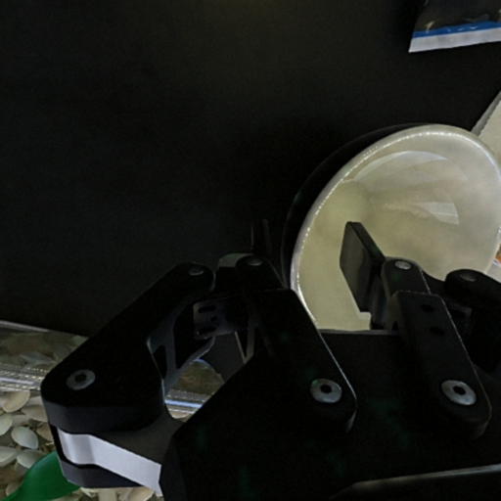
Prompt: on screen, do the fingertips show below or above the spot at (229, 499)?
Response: Above

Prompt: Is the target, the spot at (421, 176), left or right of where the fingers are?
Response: Right

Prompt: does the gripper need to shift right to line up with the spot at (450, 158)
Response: Yep

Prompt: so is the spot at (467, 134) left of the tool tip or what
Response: Nope

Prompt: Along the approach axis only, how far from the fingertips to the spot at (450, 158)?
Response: Approximately 3cm

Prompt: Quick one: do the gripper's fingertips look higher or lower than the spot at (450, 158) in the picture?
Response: Lower

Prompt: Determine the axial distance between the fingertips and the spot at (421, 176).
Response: Approximately 5cm

